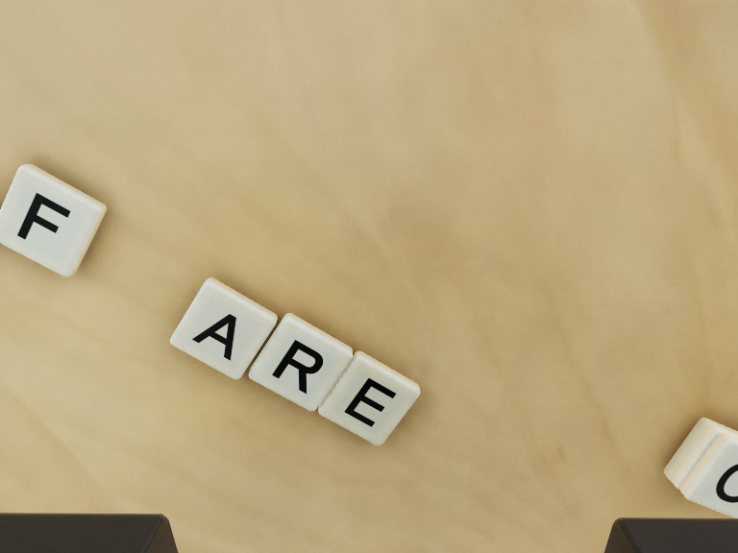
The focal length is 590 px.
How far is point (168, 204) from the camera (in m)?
0.13
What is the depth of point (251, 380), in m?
0.14
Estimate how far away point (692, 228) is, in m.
0.14
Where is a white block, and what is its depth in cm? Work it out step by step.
Position in the image: (60, 241)
Endpoints: (28, 258), (65, 183)
Apparent size = sqrt((65 - 28)^2 + (258 - 183)^2) = 84 px
Actual size: about 1.9 cm
Depth = focal length * actual size / apparent size = 590 * 1.9 / 84 = 13.3 cm
